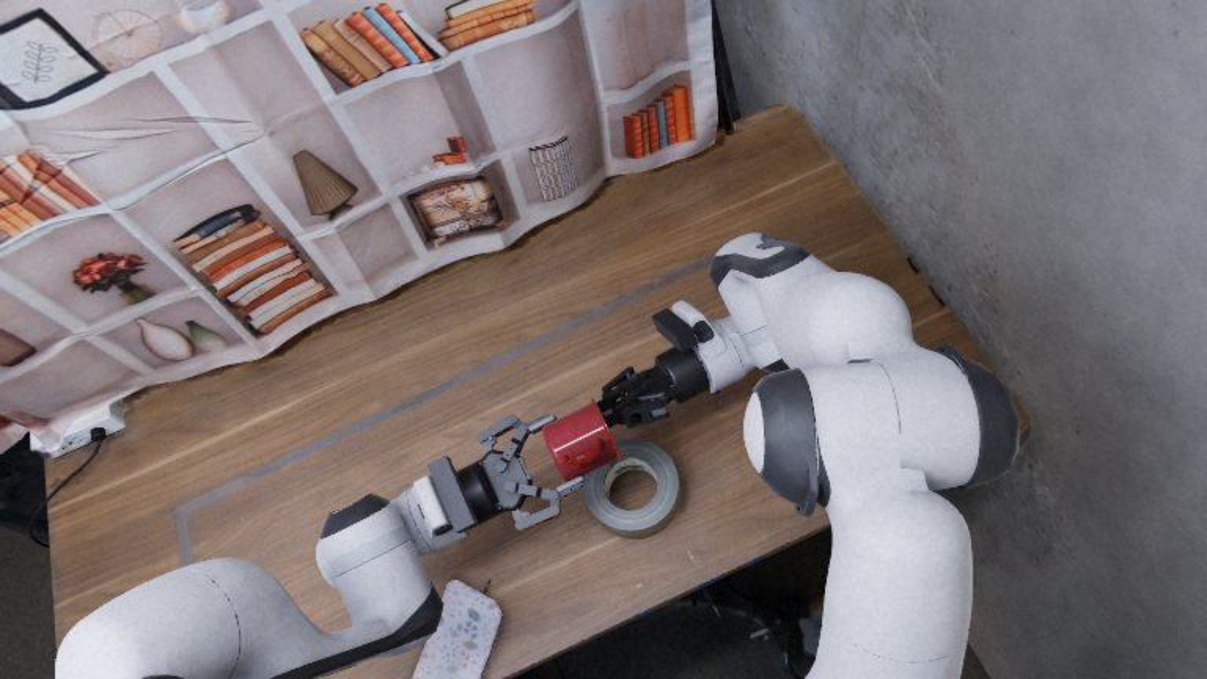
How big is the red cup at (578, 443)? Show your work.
True span ~ 7.9 cm
Edge pixels: (551, 457), (608, 429)
Span in the image = sqrt((608 - 551)**2 + (457 - 429)**2) = 64 px
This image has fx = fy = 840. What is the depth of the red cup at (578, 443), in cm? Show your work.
Distance from the camera = focal length * true span / span in the image = 840 * 7.9 / 64 = 103.7 cm
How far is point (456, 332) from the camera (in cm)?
145.6
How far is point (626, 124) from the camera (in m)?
1.404
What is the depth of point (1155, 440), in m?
0.984
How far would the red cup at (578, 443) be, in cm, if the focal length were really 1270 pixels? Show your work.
Distance from the camera = focal length * true span / span in the image = 1270 * 7.9 / 64 = 156.8 cm
